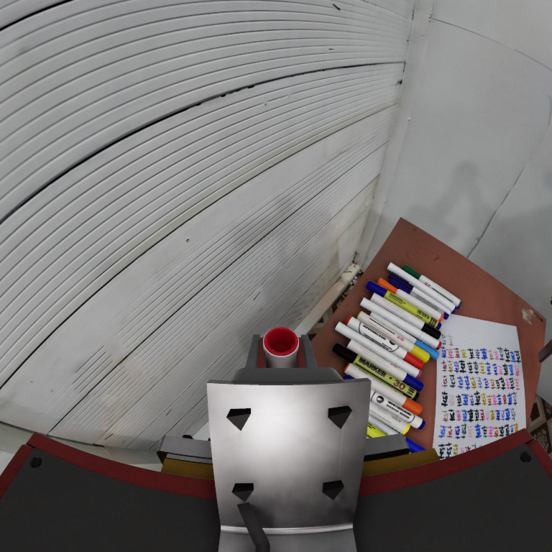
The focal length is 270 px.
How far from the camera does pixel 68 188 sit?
0.196 metres

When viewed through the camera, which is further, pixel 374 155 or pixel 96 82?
pixel 374 155

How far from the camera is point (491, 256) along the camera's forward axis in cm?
82.7

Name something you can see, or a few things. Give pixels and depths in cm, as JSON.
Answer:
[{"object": "blue-capped yellow-green marker", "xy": [415, 310], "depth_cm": 40.9}, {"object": "red-capped board marker", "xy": [353, 325], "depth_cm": 40.0}, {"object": "black-capped yellow-green marker", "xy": [342, 353], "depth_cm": 37.2}]

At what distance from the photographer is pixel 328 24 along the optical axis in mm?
305

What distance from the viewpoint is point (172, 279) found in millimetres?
396

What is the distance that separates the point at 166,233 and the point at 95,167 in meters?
0.140

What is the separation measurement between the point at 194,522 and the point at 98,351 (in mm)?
386

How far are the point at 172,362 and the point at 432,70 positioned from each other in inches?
42.25

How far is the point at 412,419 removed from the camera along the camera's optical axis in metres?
0.308

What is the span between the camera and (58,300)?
24.2cm

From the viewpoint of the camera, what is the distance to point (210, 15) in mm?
187

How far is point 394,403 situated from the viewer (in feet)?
1.066

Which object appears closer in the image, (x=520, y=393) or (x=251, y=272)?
(x=520, y=393)

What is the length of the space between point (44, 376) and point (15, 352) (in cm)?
6.9

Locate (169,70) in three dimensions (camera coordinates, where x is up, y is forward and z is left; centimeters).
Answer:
(20.7, 20.4, 10.7)

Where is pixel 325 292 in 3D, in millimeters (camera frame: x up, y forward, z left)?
(-76, 1265, -232)

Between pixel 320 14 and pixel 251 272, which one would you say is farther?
pixel 251 272
